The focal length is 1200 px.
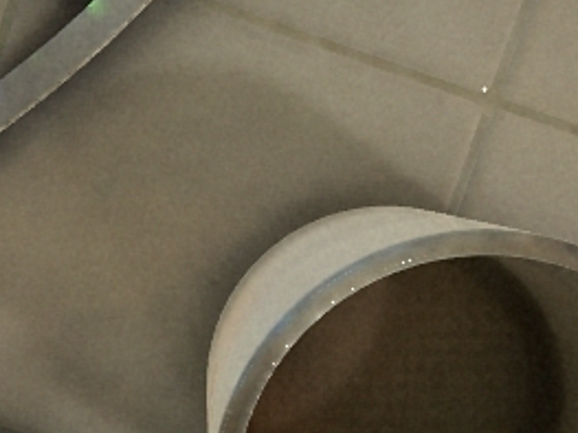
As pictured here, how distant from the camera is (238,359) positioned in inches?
7.71

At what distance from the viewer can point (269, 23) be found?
27.9 cm

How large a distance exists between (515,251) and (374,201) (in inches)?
3.98

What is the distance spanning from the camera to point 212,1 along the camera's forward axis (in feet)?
0.911

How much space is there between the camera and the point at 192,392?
28.1cm

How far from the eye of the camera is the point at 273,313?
19.3cm

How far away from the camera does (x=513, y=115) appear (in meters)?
0.283

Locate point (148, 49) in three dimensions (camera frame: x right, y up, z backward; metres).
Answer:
(-0.032, 0.039, -0.277)

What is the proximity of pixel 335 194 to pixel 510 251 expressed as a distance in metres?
0.102

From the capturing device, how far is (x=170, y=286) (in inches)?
11.00

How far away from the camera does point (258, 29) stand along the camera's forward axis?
10.96 inches

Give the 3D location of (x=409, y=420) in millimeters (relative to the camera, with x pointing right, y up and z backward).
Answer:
(27, -47, -276)

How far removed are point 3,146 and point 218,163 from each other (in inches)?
1.97

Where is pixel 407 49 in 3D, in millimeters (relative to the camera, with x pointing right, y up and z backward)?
(27, 38, -281)

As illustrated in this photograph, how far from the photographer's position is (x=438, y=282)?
0.902 ft
